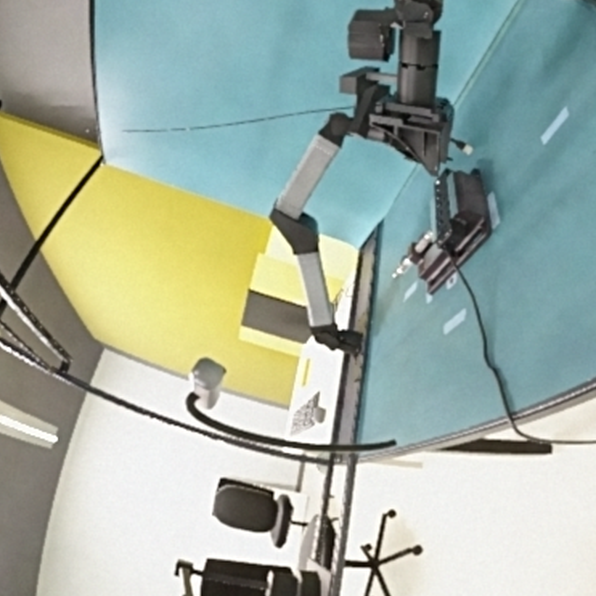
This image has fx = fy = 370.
distance from camera to the black usb hub @ (x=447, y=228)	53 cm.
the grey vise @ (x=460, y=187) depth (from camera)	53 cm.
the surface at (x=175, y=574) vs the surface at (x=376, y=244) nearer camera	The surface at (x=175, y=574).
real distance the surface at (x=376, y=244) to the black usb hub @ (x=447, y=228)	56 cm.
camera range to the surface at (x=530, y=167)	42 cm.
